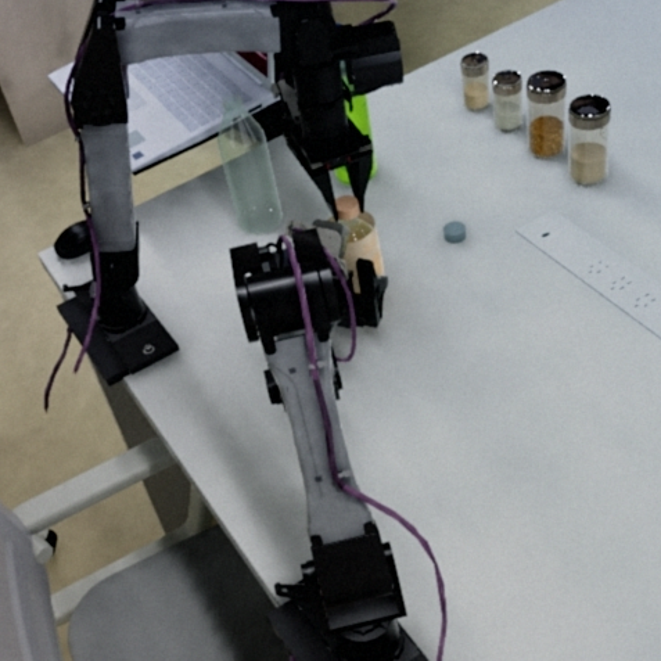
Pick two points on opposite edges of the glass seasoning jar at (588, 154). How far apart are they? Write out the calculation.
Actual span ≈ 5.5 cm
Edge pixels: (568, 154), (608, 154)
Apparent span = 608 - 568 = 40 px
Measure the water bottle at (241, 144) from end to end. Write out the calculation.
Actual span ≈ 21.4 cm
Edge pixels: (229, 94), (264, 232)
Apparent span = √((264 - 229)² + (232 - 94)²) = 142 px
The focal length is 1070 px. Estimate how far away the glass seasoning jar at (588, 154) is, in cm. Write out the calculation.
Distance = focal length × actual span / apparent span = 1070 × 5.5 / 40 = 147.1 cm
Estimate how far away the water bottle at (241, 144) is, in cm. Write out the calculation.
Distance = focal length × actual span / apparent span = 1070 × 21.4 / 142 = 161.3 cm
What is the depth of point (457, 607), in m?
1.110
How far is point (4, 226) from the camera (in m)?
3.036
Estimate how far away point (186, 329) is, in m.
1.484
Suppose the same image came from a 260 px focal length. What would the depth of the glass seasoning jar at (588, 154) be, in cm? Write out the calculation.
Distance = focal length × actual span / apparent span = 260 × 5.5 / 40 = 35.8 cm
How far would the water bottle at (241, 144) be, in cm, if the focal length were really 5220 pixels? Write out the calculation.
Distance = focal length × actual span / apparent span = 5220 × 21.4 / 142 = 786.7 cm
